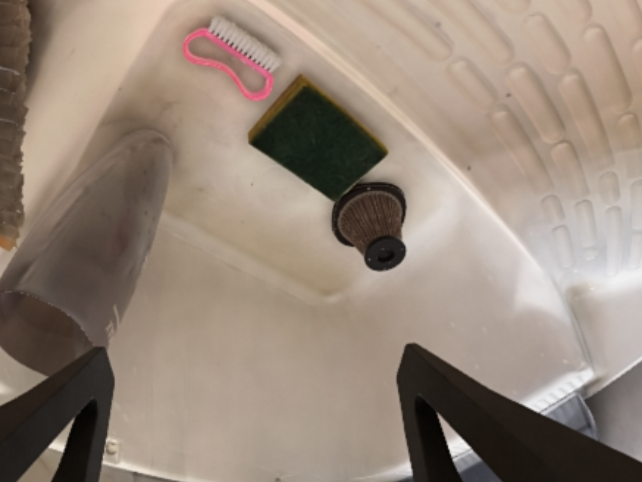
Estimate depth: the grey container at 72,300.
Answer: Around 0.206 m.
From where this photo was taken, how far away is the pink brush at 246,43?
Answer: Around 0.312 m.
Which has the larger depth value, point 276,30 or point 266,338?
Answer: Point 266,338.
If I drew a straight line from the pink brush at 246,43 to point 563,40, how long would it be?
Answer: Around 0.241 m.
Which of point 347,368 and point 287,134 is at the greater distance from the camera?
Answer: Point 347,368.
